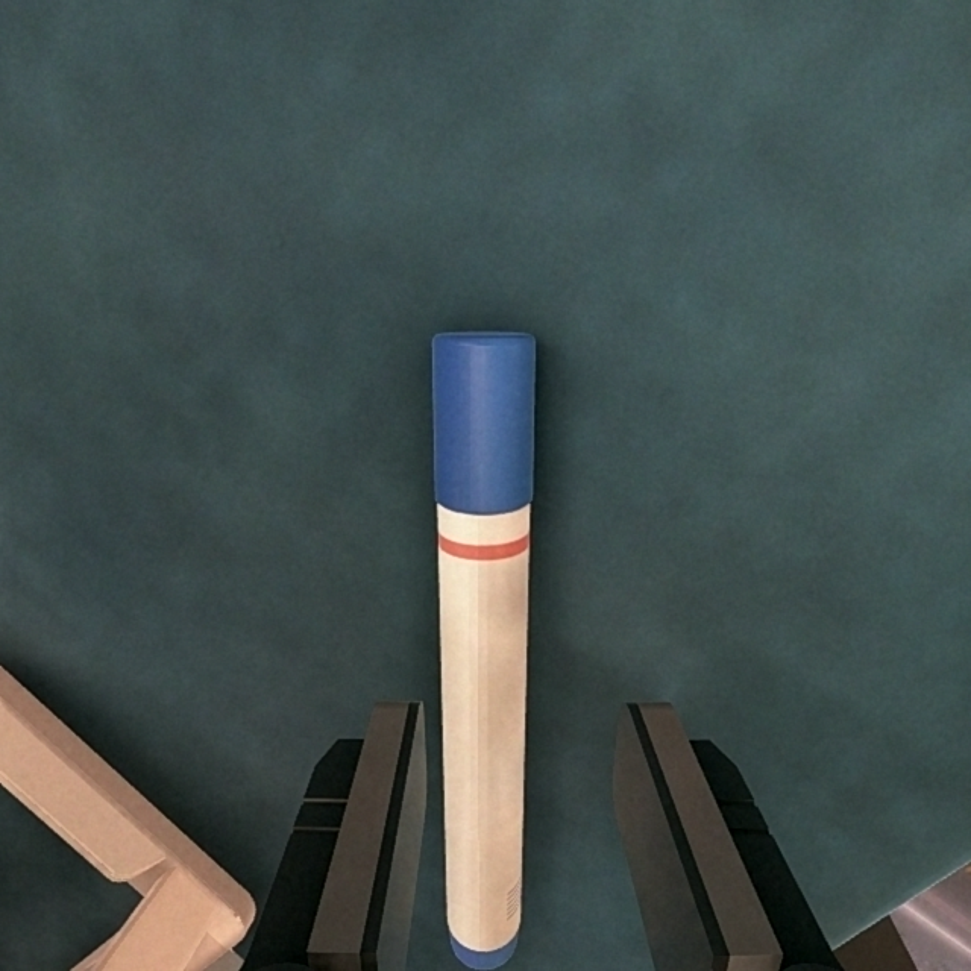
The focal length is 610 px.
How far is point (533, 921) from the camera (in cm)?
16.2
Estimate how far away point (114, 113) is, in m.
0.117
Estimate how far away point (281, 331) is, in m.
0.125
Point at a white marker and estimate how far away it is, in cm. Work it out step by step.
Pixel: (495, 744)
Endpoints: (443, 736), (524, 736)
Apparent size = 524 − 443 = 81 px
Actual size ≈ 1.7 cm
Distance = focal length × actual size ÷ apparent size = 610 × 1.7 ÷ 81 = 12.8 cm
